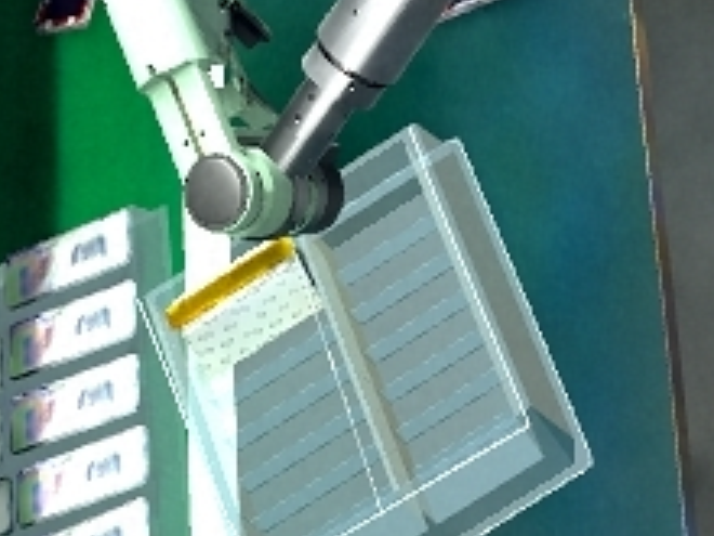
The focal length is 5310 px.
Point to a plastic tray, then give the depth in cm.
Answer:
(407, 378), 440.1 cm

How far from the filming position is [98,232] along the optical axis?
466.4 cm

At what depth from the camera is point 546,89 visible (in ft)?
14.86

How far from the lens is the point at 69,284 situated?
15.239 ft

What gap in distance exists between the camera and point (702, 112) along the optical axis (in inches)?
215.95

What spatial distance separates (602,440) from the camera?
427.6 cm

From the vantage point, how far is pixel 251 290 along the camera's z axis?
14.719 ft

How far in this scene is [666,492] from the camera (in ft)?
13.81

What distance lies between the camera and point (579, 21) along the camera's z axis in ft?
14.94
